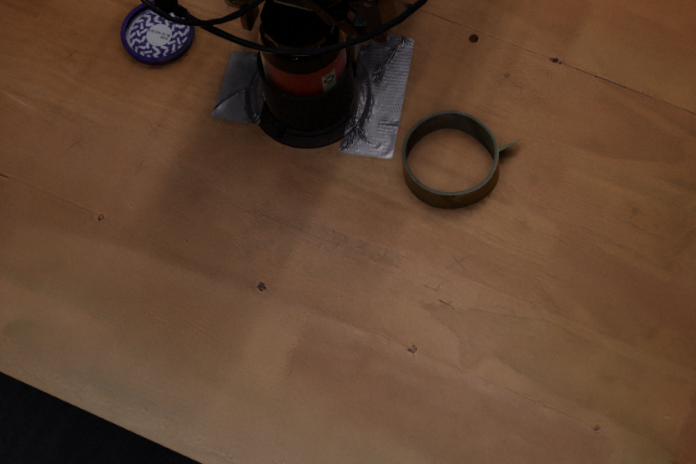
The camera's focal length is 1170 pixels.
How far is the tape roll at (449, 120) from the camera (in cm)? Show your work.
Physical span ≈ 8.9 cm
Edge pixels: (404, 137), (496, 183)
Apparent span = sqrt((496 - 404)^2 + (183 - 137)^2) = 103 px
Distance = focal length * physical span / apparent span = 1170 * 8.9 / 103 = 101.1 cm
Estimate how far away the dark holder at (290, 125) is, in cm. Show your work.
Physical span ≈ 7.8 cm
Edge pixels: (265, 98), (353, 98)
Apparent span = 353 - 265 = 88 px
Distance = focal length * physical span / apparent span = 1170 * 7.8 / 88 = 103.7 cm
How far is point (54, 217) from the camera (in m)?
1.00
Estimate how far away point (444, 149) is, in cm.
103.5
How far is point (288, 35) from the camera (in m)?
0.94
